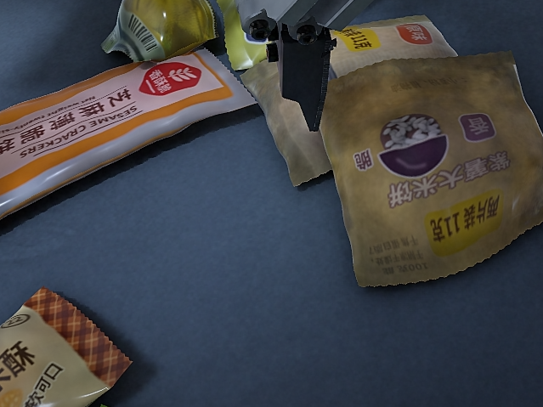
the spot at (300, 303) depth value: 11.4 in
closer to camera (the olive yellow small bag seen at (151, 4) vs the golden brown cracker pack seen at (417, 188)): The golden brown cracker pack
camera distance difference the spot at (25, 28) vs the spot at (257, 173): 3.7 in
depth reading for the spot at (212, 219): 12.7 in
